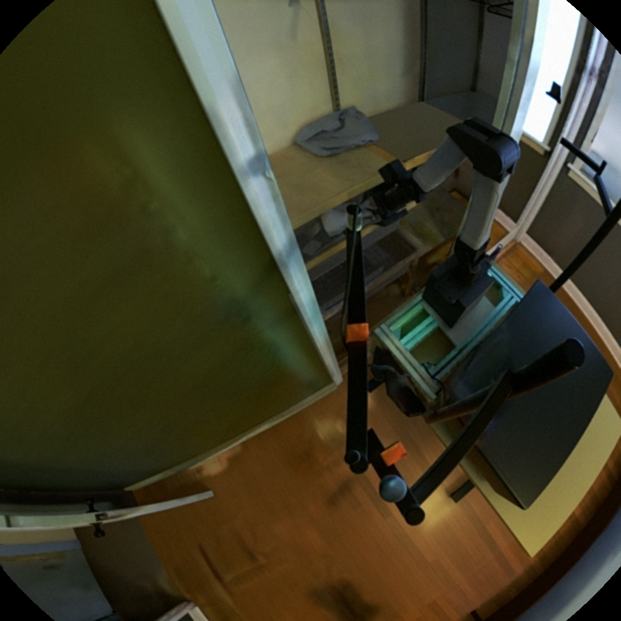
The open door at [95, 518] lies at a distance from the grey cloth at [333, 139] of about 177.2 cm.
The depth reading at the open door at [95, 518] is 58.0 cm.
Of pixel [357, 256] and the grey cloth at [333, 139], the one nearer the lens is pixel [357, 256].
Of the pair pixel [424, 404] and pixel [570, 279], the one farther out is pixel [570, 279].
